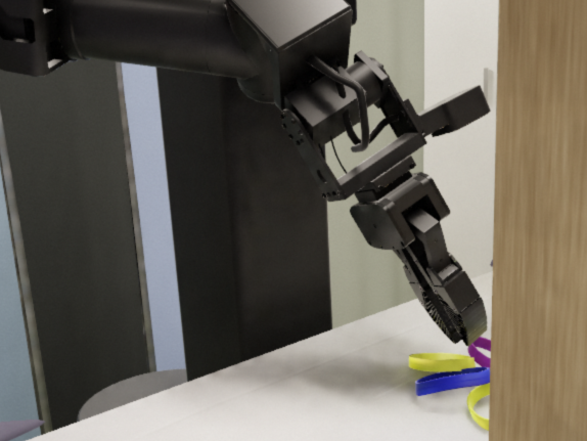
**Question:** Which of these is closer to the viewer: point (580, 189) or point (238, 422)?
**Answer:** point (580, 189)

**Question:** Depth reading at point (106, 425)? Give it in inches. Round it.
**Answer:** 25

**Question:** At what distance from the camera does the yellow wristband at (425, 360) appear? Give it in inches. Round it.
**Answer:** 26

